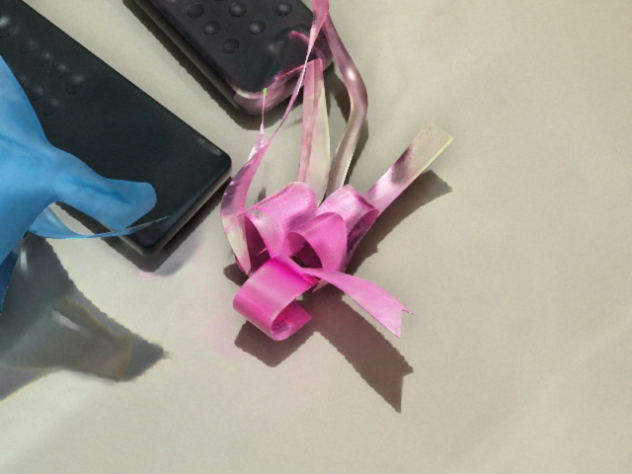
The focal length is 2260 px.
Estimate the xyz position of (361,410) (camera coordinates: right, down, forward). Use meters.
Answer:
(0.015, 0.058, 0.761)

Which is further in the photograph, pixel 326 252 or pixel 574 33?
pixel 574 33

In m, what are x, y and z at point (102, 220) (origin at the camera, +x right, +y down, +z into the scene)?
(-0.067, -0.005, 0.713)

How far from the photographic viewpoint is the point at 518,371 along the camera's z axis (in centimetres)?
76.8

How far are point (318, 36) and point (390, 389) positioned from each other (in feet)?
0.433

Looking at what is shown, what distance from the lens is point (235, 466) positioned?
2.465ft

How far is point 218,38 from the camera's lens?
80.4 centimetres

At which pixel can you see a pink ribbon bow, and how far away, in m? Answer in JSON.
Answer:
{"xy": [281, 217], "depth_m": 0.761}

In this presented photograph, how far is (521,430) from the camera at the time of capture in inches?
29.87

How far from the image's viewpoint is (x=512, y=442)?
75.7 cm

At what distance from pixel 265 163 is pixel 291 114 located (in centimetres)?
2.2

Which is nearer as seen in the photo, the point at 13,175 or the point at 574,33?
the point at 13,175

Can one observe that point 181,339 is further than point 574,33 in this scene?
No

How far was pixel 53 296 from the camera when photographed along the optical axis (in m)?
0.777

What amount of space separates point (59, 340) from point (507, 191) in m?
0.165

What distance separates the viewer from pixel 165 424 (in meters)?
0.757

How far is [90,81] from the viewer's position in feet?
2.621

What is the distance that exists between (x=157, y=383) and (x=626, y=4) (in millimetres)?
225
